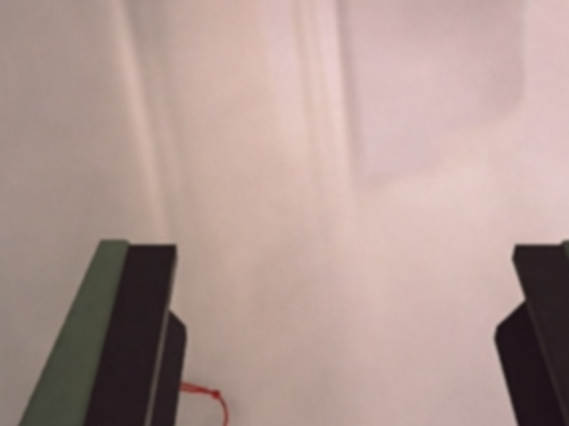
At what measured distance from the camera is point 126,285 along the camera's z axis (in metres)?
0.12

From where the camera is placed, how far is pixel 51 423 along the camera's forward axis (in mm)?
96

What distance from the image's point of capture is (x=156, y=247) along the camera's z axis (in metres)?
0.12

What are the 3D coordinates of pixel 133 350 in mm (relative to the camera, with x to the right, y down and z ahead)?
(-20, 18, 107)

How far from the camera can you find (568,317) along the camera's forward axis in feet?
0.36

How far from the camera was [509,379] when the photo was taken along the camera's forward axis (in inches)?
4.97

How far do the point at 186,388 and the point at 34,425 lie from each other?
9.16 inches

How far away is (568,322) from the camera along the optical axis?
110 millimetres

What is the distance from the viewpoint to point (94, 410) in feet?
0.32

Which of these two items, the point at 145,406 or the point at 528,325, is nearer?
the point at 145,406

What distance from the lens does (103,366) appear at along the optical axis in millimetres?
104

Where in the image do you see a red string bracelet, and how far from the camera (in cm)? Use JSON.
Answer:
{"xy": [214, 393], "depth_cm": 32.6}

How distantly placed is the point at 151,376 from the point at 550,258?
0.06 m

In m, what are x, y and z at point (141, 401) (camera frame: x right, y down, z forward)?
(-0.018, 0.024, 0.100)
